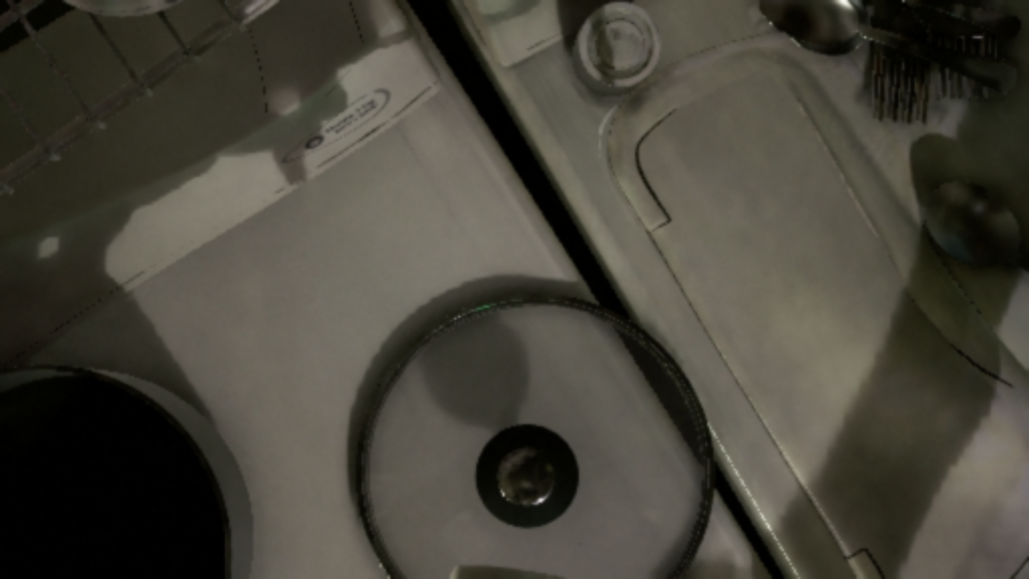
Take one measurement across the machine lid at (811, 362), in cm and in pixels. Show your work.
Actual size ~ 10.3 cm
Endpoints: (748, 402), (914, 299)
Size in pixels = sqrt((914 - 748)**2 + (402 - 299)**2) = 195 px
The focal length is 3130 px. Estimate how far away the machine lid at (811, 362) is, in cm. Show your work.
Depth = focal length * actual size / size in pixels = 3130 * 10.3 / 195 = 165.3 cm
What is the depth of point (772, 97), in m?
1.67
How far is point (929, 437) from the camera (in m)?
1.65
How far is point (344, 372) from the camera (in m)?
1.68
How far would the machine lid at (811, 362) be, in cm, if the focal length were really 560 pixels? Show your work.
Depth = focal length * actual size / size in pixels = 560 * 10.3 / 195 = 29.6 cm
